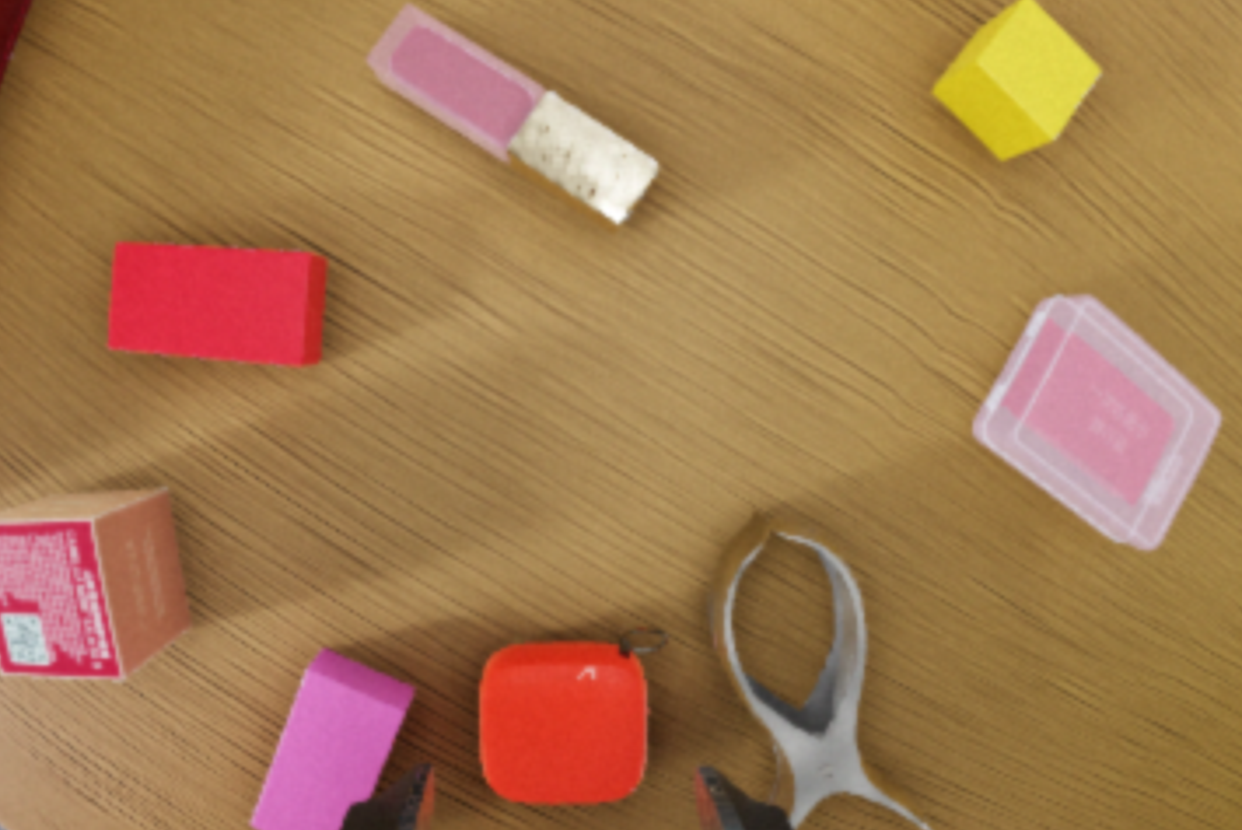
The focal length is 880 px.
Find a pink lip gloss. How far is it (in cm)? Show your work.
Location: (425, 57)
Opposite edges: (385, 33), (637, 199)
Size in pixels = √((637 − 385)² + (199 − 33)²) = 302 px
Physical size ≈ 8.0 cm
Depth = focal length × physical size ÷ size in pixels = 880 × 8.0 ÷ 302 = 23.3 cm
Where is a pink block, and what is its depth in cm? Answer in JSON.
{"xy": [313, 765], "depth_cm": 22.1}
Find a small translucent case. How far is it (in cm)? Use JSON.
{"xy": [1117, 411], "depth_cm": 21.4}
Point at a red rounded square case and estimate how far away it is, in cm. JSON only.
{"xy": [572, 737], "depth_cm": 21.9}
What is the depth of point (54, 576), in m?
0.193
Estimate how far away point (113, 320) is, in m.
0.223
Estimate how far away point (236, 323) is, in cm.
22.3
